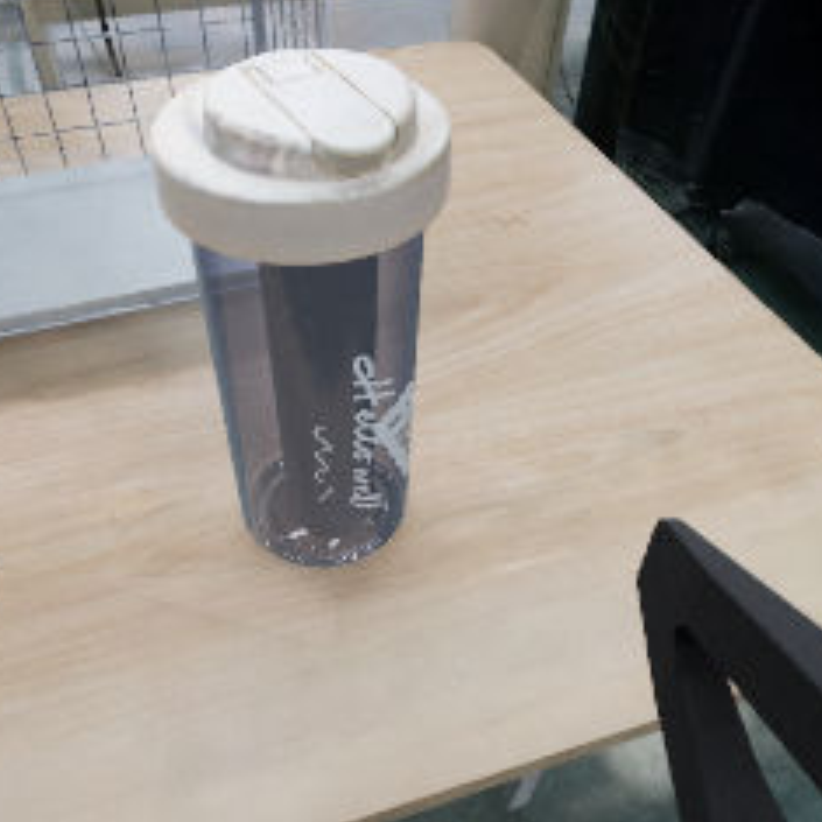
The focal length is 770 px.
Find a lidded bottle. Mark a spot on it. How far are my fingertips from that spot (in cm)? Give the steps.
Where the fingertips would meet: at (308, 547), depth ≈ 11.4 cm
Lidded bottle: at (337, 236), depth ≈ 19.2 cm
Ahead = object depth − fingertip depth = 19.2 − 11.4 = 7.8 cm
Right of the fingertips ≈ 0.1 cm
Down from the fingertips ≈ -7.2 cm
Total distance = √(ahead² + right² + down²) = √(7.8² + 0.1² + (-7.2)²) = 10.6 cm
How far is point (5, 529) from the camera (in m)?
0.333
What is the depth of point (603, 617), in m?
0.306
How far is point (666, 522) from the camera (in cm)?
10.7
